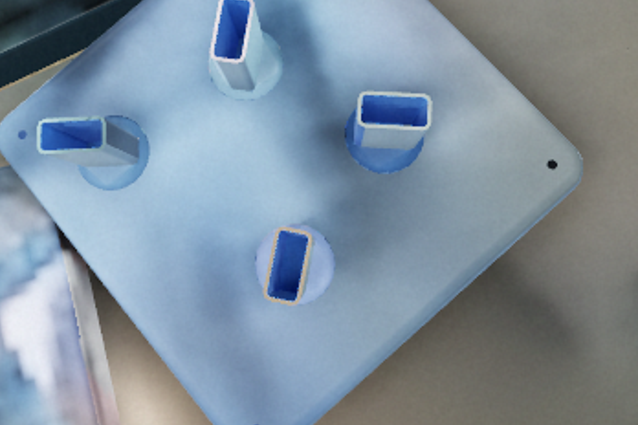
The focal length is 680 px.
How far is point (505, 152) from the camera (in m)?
0.201
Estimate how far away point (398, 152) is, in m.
0.200
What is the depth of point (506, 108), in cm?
20.3
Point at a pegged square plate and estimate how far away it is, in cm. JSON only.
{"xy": [255, 99], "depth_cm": 21.0}
